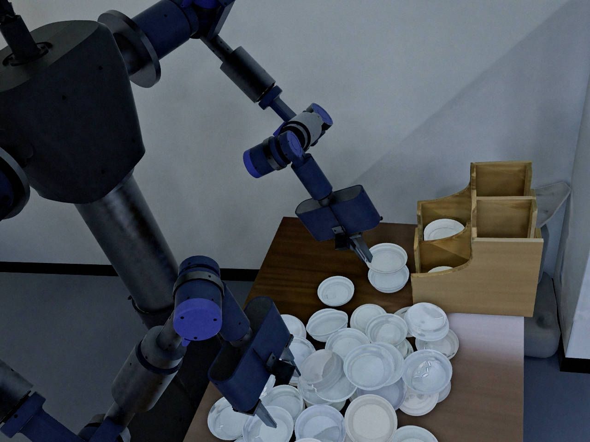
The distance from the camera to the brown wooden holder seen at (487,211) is 1.043 meters.
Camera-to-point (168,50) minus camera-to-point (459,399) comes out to 0.229 meters.
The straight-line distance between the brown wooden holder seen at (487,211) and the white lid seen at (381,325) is 0.306 meters.
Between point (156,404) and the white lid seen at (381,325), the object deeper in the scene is point (156,404).
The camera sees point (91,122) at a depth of 0.994 meters.
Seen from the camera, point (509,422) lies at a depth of 0.924 meters.
